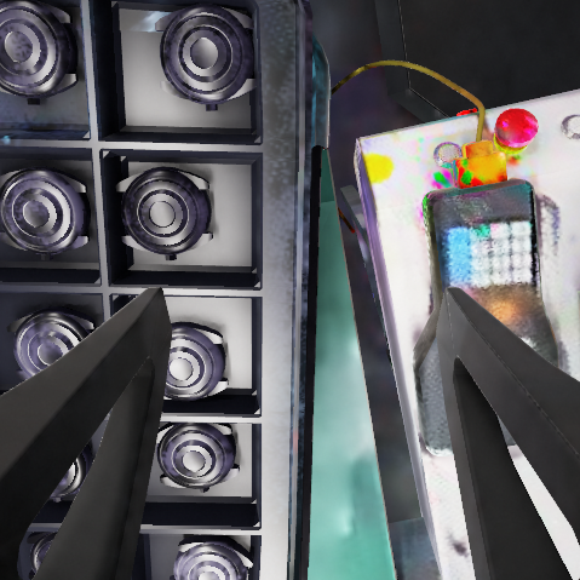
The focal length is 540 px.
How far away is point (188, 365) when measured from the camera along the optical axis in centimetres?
26.1

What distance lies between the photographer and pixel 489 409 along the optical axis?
104 millimetres

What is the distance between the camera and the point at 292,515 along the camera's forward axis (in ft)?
0.933

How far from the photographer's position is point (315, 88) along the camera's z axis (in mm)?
234

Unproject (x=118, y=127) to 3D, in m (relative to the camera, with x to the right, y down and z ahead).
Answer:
(-0.075, -0.072, 0.239)

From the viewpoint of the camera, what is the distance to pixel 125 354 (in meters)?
0.094

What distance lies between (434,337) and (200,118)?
0.886 ft

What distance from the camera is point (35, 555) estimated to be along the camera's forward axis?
29.8cm

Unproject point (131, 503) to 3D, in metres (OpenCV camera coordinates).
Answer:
(-0.028, 0.038, 0.101)

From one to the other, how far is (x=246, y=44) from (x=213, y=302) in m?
0.117

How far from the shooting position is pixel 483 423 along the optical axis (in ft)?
0.338

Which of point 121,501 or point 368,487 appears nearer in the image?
point 121,501

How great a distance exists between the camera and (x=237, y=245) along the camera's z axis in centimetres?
25.6

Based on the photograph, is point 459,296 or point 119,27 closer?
point 459,296

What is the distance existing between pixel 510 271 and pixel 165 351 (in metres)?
0.354

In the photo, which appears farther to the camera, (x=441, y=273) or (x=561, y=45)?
(x=561, y=45)

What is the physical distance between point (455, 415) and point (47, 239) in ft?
0.668
